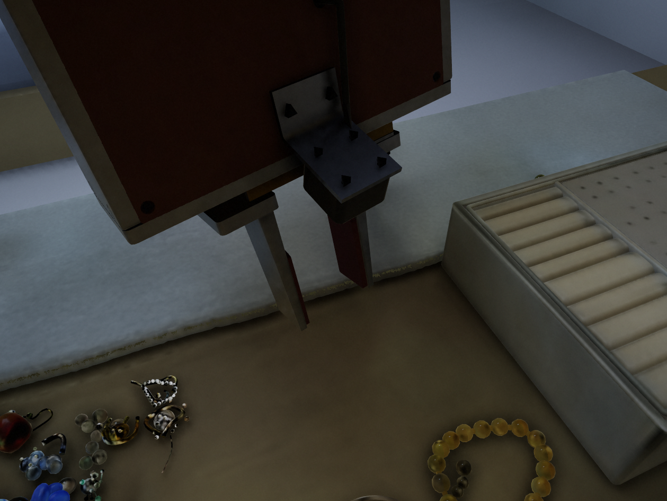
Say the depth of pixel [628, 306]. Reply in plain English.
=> Around 256 millimeters.
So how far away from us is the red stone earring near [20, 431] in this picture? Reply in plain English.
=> Around 261 millimeters.
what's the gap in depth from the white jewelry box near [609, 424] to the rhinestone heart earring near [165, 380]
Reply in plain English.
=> I'd say 55 millimeters.
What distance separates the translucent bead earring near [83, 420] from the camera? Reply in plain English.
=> I'd estimate 270 millimeters.
